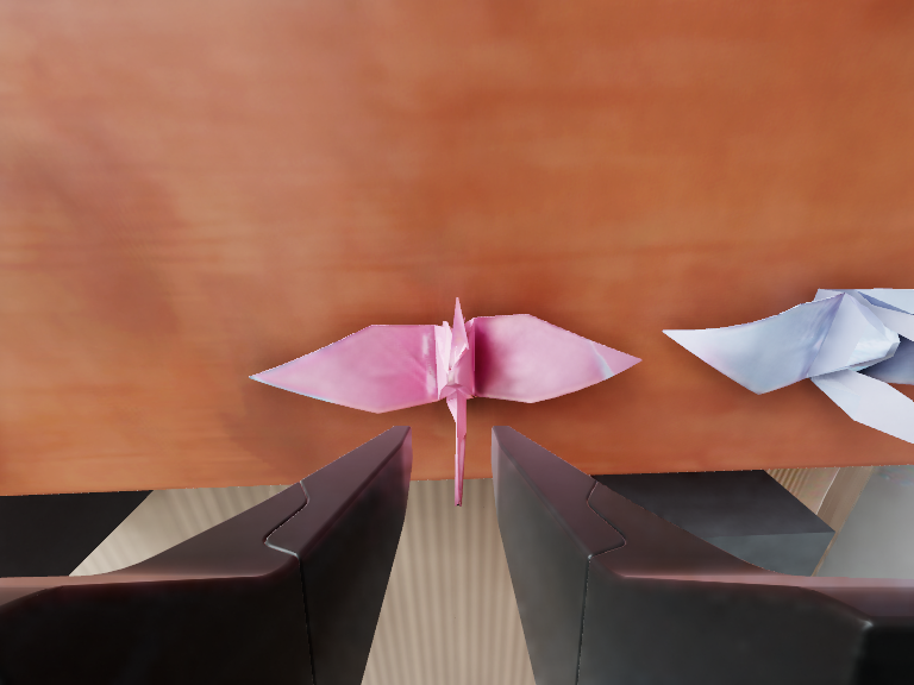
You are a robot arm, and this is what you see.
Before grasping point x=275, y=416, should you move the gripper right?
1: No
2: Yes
1: No
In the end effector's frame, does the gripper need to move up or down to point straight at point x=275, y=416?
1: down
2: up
1: down
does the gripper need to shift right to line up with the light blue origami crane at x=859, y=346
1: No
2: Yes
2: Yes
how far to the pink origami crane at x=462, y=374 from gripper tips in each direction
3 millimeters to the right; 10 millimeters up; 30 millimeters forward
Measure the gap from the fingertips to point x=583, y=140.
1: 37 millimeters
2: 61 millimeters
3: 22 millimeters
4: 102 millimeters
4: 102 millimeters
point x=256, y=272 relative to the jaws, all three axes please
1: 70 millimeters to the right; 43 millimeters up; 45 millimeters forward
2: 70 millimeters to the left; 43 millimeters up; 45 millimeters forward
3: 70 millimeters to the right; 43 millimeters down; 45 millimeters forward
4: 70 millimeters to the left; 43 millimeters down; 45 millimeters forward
2: 70 millimeters to the left; 43 millimeters up; 45 millimeters forward
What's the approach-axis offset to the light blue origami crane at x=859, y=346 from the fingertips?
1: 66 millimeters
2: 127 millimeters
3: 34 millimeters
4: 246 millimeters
3: 34 millimeters
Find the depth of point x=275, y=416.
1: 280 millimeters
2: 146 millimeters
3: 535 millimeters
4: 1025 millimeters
2: 146 millimeters
